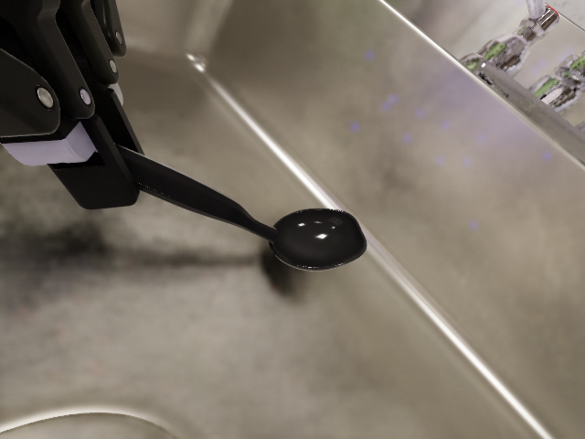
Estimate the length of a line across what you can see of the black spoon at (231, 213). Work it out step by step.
True span ≈ 14.0 cm
Edge pixels: (136, 185), (363, 252)
Span in pixels = sqrt((363 - 136)^2 + (252 - 185)^2) = 237 px
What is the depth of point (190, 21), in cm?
27.6
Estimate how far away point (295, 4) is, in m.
0.236
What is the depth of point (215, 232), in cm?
16.1
